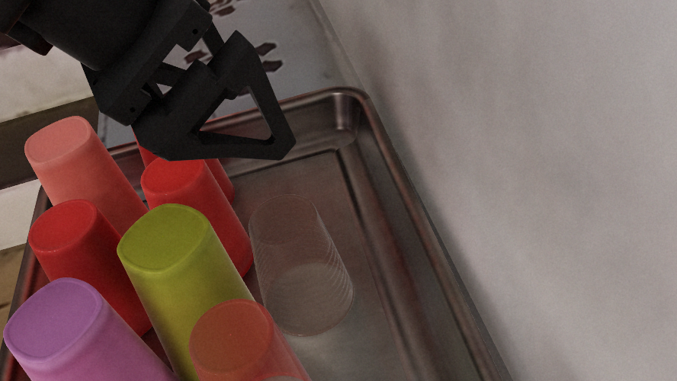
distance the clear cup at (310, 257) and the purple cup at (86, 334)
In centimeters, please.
15.2 centimeters

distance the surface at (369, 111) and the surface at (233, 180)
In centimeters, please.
15.1 centimeters

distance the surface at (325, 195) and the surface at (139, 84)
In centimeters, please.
32.3 centimeters

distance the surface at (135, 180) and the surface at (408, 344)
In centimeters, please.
33.7 centimeters

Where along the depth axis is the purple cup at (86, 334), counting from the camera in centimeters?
34.7 centimeters

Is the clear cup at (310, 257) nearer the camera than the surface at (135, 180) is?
yes

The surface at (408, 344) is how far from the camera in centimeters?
45.2 centimeters

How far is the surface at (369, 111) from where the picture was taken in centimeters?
58.7 centimeters

